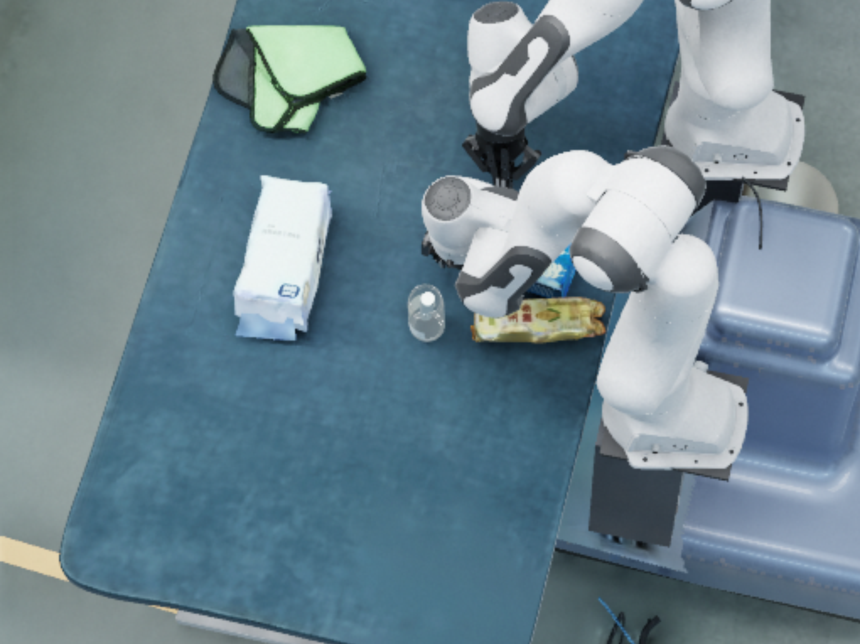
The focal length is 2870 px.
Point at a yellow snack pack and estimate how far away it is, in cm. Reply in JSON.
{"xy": [538, 312], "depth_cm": 443.8}
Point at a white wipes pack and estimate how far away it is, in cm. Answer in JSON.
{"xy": [275, 305], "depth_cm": 438.3}
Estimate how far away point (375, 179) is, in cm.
456.4
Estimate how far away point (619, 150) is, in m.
4.601
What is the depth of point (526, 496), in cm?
438.0
